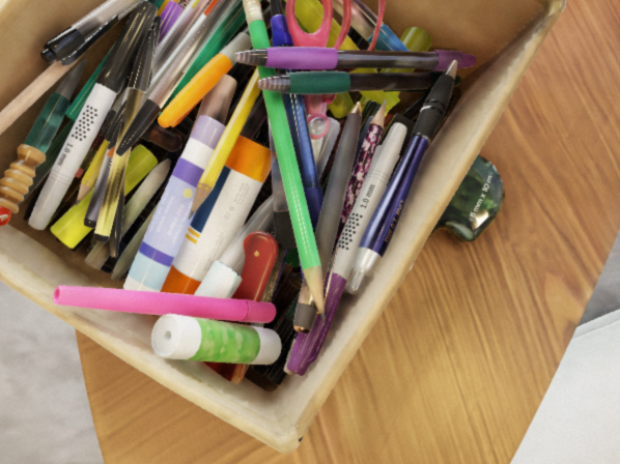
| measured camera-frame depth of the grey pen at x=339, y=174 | 261 mm |
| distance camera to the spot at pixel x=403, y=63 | 280 mm |
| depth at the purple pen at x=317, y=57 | 259 mm |
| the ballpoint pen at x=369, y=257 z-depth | 247 mm |
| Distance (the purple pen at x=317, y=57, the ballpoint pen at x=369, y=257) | 103 mm |
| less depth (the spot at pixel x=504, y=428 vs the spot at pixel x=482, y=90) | the spot at pixel x=482, y=90 |
